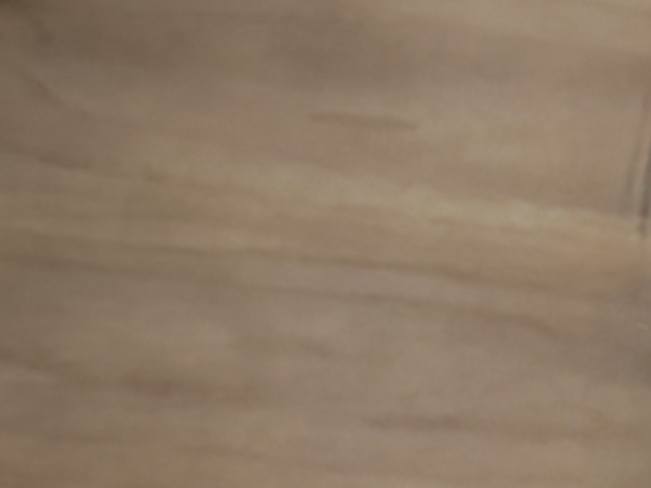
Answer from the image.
Work out how far the surface at (209,164) is from the camera's viewpoint. Use cm. Tell me briefly. Answer: About 35 cm from the camera.
Compute the depth of the surface at (107,96) in camera coordinates. Use cm. Tell me briefly. Answer: Depth: 36 cm.
I need the actual distance from the surface at (624,468) to the surface at (107,96), not the on-screen one. Use cm. Tell me briefly. Answer: Best guess: 24 cm.
How far is the surface at (426,88) from me, looking through this camera? Use cm. Tell me briefly. Answer: Close to 36 cm.
